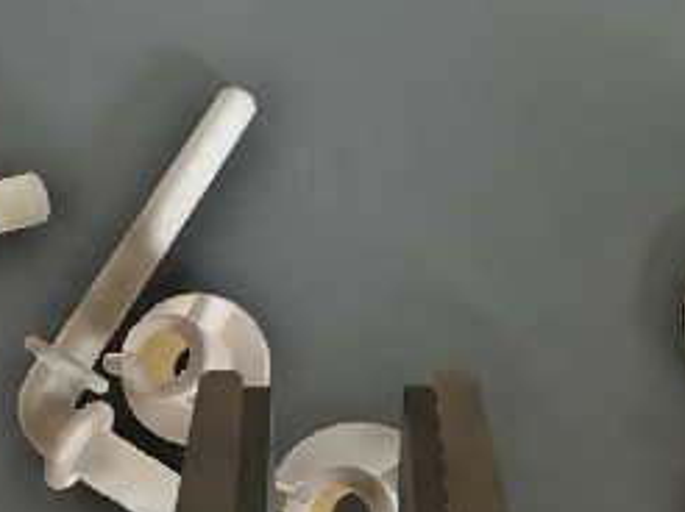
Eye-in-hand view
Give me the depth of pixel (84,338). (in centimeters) Around 17.2 centimeters.
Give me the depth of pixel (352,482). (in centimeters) Around 12.3 centimeters.
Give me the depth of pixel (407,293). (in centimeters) Around 17.8 centimeters.
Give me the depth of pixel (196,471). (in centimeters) Around 10.5 centimeters.
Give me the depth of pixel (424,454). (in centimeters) Around 10.8 centimeters.
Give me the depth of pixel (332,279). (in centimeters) Around 18.0 centimeters.
